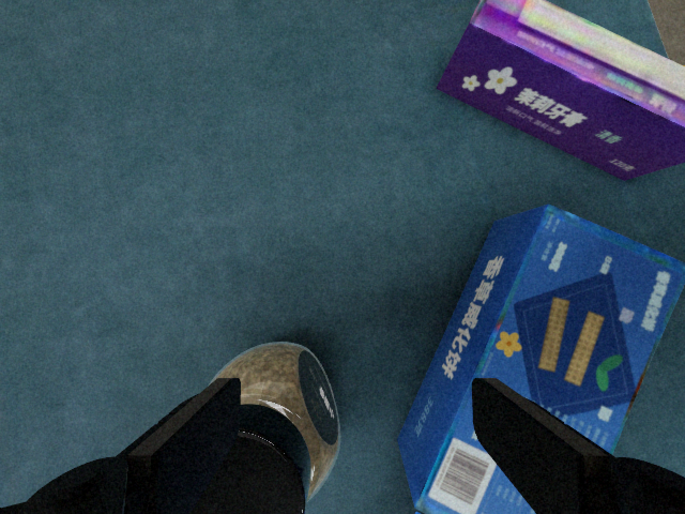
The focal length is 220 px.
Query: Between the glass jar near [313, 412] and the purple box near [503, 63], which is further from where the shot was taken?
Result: purple box
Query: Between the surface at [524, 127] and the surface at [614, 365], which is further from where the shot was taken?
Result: surface at [524, 127]
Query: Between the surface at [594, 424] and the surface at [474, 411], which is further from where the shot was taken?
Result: surface at [594, 424]
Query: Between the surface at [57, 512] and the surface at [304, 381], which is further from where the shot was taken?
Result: surface at [304, 381]
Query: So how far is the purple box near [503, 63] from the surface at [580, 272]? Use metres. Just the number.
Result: 0.156
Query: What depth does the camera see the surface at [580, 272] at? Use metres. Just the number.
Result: 0.145
